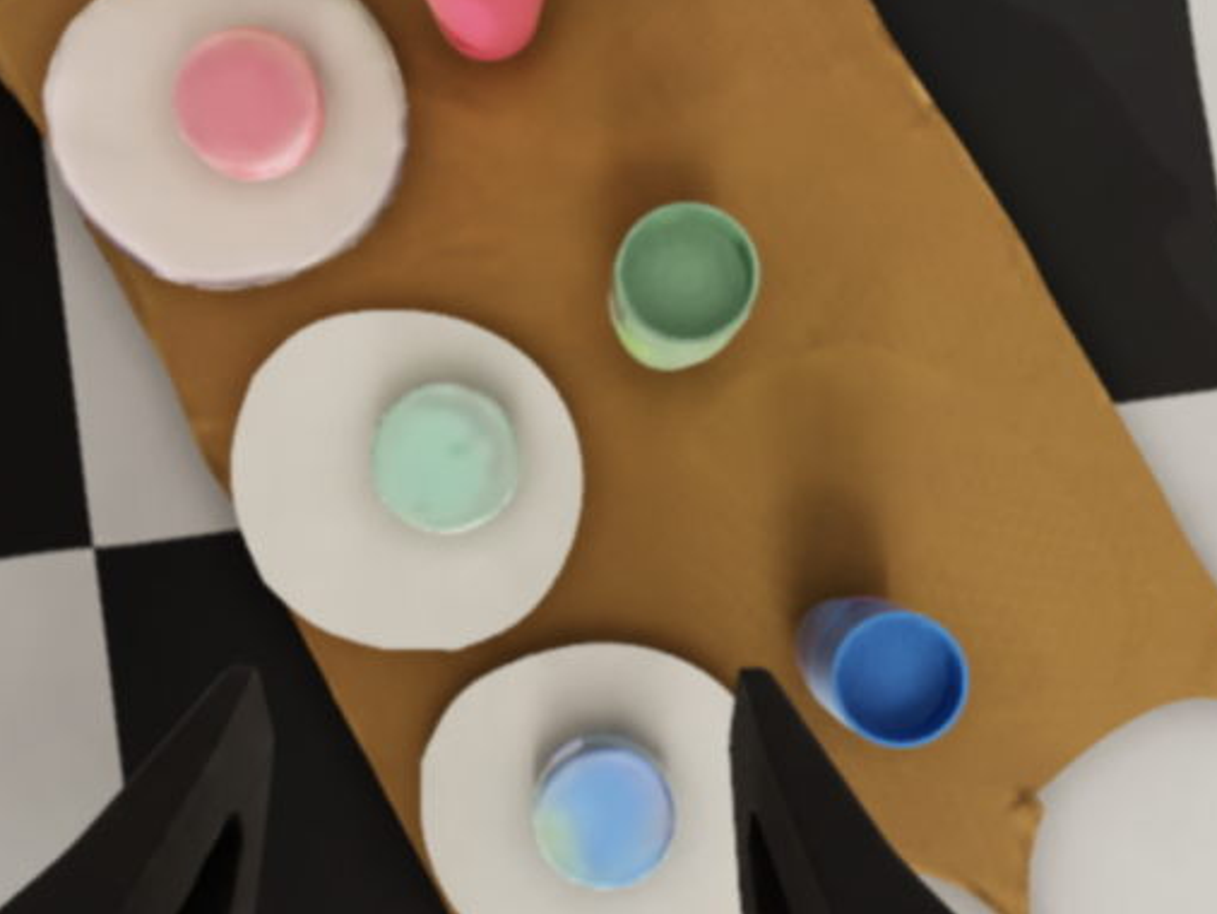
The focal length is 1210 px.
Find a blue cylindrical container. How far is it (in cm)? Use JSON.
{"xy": [893, 691], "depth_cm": 21.5}
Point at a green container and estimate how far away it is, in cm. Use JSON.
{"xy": [698, 268], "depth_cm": 22.1}
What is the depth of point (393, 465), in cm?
24.6
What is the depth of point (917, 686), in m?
0.215
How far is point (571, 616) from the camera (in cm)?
25.7
